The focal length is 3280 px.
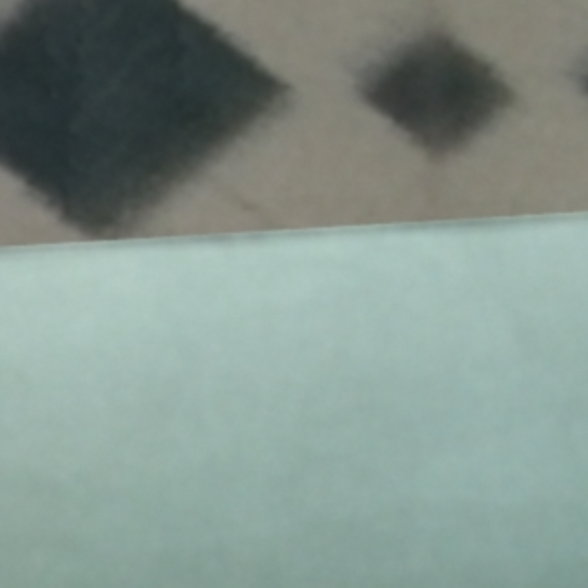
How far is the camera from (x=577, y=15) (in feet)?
5.16

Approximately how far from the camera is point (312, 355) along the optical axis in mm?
1017

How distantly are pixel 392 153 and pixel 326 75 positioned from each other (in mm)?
53

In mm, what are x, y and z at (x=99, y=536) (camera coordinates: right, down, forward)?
(-58, 72, 976)

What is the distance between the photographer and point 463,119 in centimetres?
153.2

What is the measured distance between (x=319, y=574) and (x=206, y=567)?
33 millimetres

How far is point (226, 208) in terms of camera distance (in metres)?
1.49

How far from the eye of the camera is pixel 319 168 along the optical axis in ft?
4.95

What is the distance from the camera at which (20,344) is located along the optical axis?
1.01 meters

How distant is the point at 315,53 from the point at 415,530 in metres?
0.59

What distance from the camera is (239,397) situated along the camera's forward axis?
1.01 meters

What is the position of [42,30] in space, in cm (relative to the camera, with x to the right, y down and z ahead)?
(-11.8, -12.4, 154.0)

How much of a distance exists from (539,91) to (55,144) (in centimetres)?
23.0

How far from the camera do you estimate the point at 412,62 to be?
154.8 cm

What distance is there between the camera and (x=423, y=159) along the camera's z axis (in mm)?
1517

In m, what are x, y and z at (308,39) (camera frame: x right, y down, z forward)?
(0.007, -0.121, 1.551)
